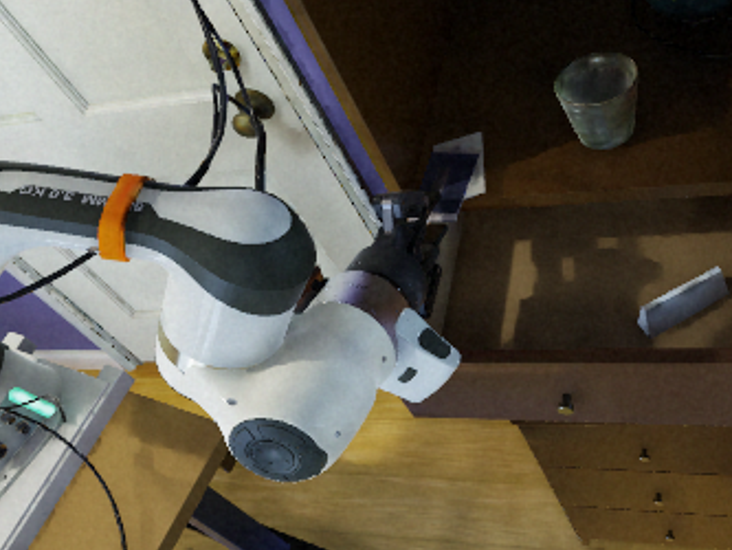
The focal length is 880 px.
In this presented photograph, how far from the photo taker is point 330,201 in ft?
5.404

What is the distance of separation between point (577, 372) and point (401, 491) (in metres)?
1.268

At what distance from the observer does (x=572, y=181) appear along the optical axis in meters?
0.856

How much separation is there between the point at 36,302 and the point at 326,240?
0.930m

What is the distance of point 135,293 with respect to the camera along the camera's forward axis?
217.4 centimetres

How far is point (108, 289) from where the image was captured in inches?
85.42

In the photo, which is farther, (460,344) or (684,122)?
(460,344)

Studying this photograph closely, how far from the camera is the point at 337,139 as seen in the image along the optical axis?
1.477 metres

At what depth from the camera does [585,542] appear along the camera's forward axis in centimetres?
172.9

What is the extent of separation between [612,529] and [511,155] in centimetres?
95.0

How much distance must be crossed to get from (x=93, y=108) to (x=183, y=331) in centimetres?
105.5

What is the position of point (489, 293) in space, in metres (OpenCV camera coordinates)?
(0.137, 0.021, 0.966)

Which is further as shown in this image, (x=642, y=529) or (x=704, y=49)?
(x=642, y=529)

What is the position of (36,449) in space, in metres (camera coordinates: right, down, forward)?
(-0.444, 0.235, 1.213)

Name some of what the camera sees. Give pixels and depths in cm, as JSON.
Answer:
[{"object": "cup", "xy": [603, 97], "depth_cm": 87.1}, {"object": "cabinet bottom drawer", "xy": [664, 535], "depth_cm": 156.2}, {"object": "dark booklet", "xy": [462, 159], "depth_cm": 92.2}]

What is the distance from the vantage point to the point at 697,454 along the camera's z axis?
1247 millimetres

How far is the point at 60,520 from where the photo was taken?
1.187 m

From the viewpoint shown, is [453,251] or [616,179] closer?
[616,179]
